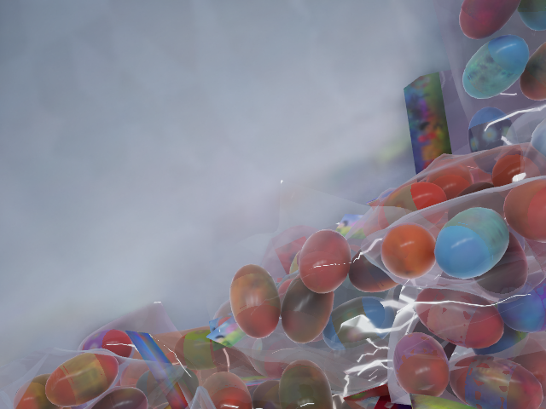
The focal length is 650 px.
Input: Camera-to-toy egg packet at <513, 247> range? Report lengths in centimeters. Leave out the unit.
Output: 27.7
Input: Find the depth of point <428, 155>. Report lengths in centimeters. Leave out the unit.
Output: 41.5
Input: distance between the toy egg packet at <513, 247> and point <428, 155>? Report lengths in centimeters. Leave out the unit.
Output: 14.6
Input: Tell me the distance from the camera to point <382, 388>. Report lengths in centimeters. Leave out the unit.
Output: 33.5
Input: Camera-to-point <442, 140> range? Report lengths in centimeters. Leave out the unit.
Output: 41.3
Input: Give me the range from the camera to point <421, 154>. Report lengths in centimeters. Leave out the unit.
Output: 41.7
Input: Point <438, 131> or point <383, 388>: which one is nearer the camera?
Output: point <383, 388>
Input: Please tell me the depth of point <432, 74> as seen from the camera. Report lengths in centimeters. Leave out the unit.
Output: 42.3
